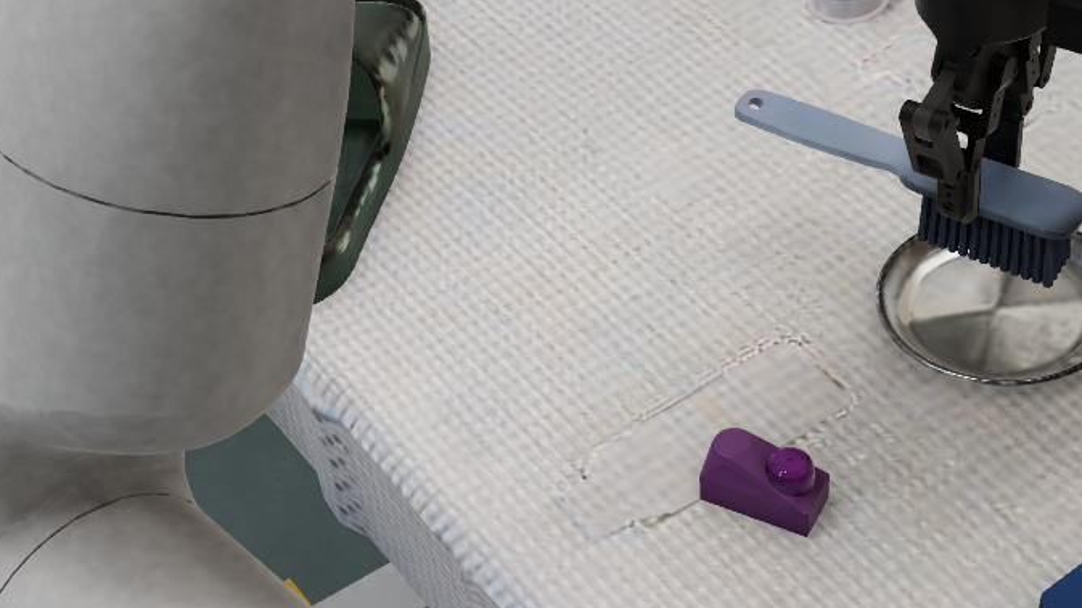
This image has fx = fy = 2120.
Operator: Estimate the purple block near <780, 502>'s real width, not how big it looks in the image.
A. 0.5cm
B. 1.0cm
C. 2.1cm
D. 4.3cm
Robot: D
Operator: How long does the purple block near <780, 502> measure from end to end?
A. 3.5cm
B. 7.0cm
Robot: B
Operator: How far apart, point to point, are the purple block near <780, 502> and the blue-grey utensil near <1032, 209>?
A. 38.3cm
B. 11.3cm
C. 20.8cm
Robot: C
